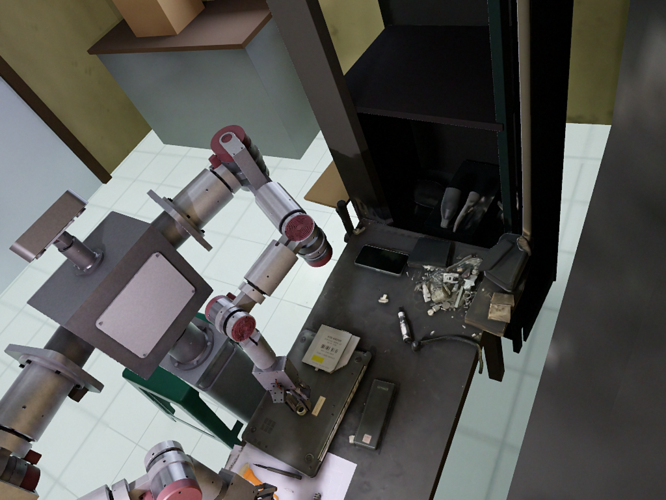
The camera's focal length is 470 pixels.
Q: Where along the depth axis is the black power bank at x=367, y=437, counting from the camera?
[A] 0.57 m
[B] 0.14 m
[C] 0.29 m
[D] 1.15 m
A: [D] 1.15 m
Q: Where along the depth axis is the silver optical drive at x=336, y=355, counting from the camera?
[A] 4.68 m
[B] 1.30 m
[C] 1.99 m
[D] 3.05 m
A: [B] 1.30 m
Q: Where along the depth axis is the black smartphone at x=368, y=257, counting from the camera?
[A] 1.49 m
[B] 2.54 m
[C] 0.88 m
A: [A] 1.49 m
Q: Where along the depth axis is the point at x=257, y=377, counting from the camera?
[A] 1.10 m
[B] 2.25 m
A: [A] 1.10 m
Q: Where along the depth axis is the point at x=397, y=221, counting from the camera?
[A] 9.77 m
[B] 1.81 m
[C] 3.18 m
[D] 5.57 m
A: [B] 1.81 m
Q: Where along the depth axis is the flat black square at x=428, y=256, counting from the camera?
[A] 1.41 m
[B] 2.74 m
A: [A] 1.41 m
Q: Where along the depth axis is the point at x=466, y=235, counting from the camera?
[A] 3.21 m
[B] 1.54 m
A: [B] 1.54 m
